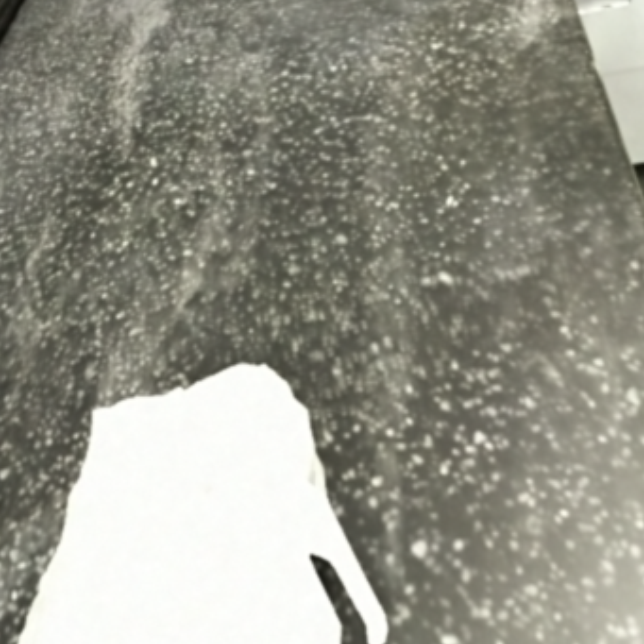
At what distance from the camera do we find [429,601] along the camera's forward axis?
19.7 cm

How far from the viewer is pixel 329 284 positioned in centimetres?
25.7

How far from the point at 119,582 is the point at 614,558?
0.355ft

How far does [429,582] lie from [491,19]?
226mm

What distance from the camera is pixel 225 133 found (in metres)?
0.318

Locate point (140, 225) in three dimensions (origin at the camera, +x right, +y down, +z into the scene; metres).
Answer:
(-0.072, -0.038, 0.296)

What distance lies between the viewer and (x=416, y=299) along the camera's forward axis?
0.246 meters

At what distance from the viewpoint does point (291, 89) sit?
0.325m

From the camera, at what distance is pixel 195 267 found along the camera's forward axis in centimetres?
27.6

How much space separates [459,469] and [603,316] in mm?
59

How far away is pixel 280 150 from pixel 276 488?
0.170 meters

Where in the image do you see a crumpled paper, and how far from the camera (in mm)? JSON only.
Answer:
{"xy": [174, 537], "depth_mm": 166}

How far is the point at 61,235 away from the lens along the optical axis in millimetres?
304

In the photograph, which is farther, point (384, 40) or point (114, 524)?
point (384, 40)

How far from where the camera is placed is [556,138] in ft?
0.891

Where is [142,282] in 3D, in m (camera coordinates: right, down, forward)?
(-0.067, -0.015, 0.277)
